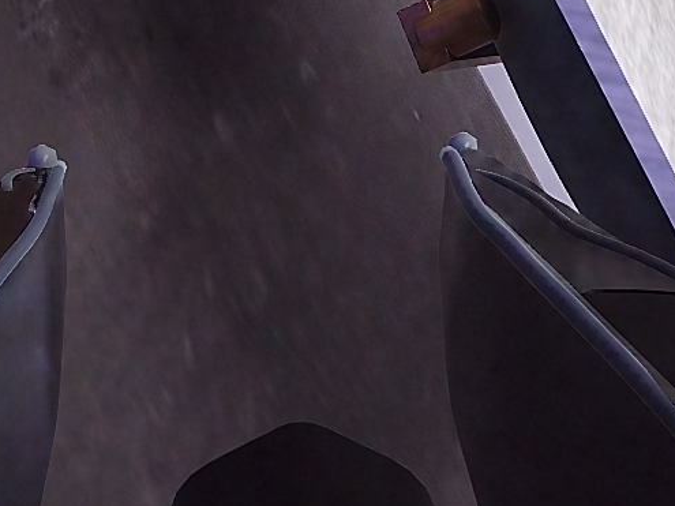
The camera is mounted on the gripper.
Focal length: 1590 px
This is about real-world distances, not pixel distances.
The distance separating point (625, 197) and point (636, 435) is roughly 8 in.
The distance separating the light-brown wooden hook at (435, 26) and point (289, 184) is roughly 8 in.
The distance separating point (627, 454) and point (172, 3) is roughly 15 in.
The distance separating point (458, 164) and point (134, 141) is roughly 11 in.
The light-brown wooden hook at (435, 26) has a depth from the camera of 11 in.
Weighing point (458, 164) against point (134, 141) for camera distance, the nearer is point (458, 164).
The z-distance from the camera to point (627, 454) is 4 in.
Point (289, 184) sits 19 in from the camera.
